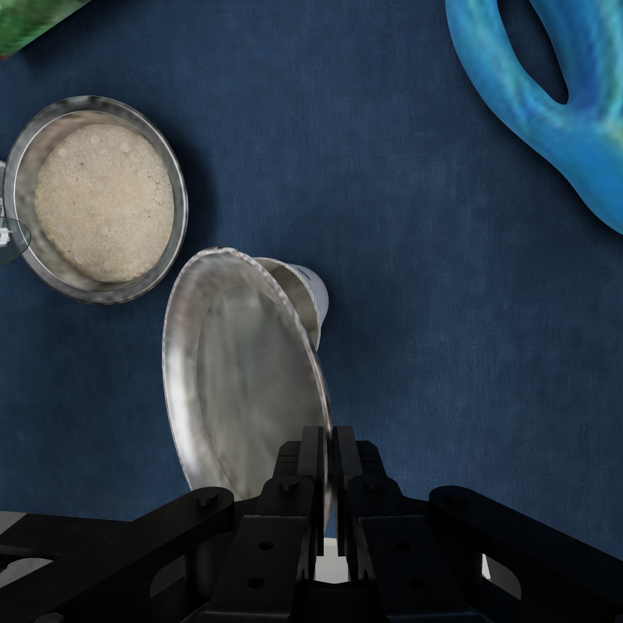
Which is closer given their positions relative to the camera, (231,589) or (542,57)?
(231,589)

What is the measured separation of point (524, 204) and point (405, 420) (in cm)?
16.7

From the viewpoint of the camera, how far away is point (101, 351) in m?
0.378

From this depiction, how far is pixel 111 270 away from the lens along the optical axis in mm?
334

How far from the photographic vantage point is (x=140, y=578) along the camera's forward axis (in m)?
0.085

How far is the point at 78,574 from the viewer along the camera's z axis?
81 mm

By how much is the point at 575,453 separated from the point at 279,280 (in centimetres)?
23.7

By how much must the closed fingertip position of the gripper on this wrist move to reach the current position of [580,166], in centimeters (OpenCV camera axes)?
(13.4, -12.4, 9.3)

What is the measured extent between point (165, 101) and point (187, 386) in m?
0.205

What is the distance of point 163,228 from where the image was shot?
0.319 metres

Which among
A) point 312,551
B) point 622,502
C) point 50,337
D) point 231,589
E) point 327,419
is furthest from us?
point 50,337

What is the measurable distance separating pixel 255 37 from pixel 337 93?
6.6 cm

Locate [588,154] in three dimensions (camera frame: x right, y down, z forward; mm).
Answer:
(139, -79, 234)

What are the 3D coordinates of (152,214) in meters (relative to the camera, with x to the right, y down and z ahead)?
(-0.109, -0.067, 0.319)

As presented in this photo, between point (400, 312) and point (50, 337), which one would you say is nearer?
point (400, 312)

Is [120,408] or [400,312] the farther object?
[120,408]

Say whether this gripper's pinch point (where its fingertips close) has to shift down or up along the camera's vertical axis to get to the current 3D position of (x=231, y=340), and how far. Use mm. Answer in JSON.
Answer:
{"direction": "up", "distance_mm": 35}

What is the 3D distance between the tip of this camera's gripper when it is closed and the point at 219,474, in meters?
0.109

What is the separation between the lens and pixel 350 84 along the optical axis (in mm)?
300

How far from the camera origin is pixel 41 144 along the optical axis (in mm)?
318

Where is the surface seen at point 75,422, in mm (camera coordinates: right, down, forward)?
(-202, 95, 398)

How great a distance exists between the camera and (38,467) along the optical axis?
1.366 ft

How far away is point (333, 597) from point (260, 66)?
1.033 feet

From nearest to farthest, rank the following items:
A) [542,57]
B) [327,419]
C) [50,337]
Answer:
[327,419]
[542,57]
[50,337]

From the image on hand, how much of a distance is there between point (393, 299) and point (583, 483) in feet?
0.604

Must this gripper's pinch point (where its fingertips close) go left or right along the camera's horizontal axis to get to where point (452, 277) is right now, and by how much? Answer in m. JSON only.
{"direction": "right", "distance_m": 0.089}

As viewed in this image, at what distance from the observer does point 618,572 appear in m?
0.079
